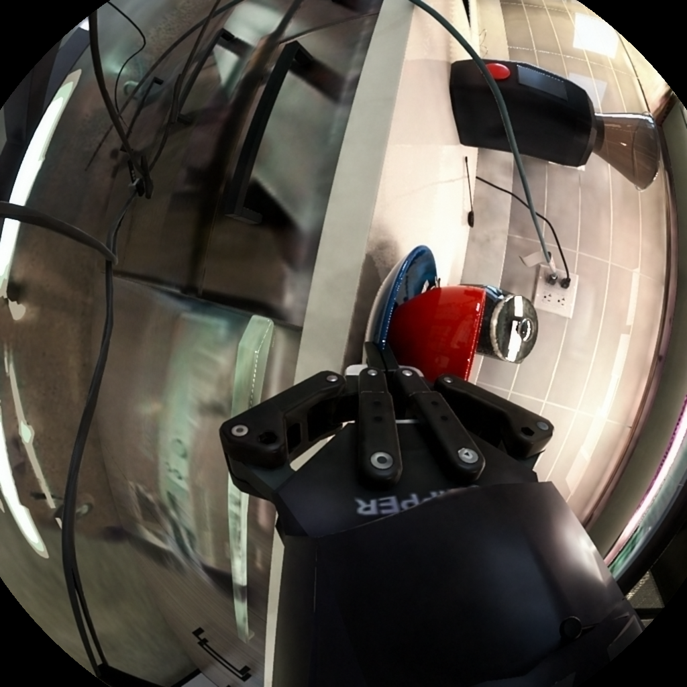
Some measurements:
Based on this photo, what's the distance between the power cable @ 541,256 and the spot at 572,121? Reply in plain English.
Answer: The distance is about 33.3 centimetres.
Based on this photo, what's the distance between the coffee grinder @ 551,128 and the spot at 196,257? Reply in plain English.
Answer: The distance is about 50.9 centimetres.
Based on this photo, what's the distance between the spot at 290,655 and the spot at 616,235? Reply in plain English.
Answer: The distance is about 92.5 centimetres.
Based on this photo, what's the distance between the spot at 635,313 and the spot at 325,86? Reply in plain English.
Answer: The distance is about 84.2 centimetres.
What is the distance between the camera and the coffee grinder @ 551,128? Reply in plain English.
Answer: It's roughly 24.7 centimetres from the lens.
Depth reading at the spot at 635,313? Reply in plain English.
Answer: 46.7 centimetres, roughly.
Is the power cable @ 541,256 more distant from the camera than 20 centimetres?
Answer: Yes.
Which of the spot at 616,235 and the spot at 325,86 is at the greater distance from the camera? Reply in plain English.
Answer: Looks like the spot at 616,235.
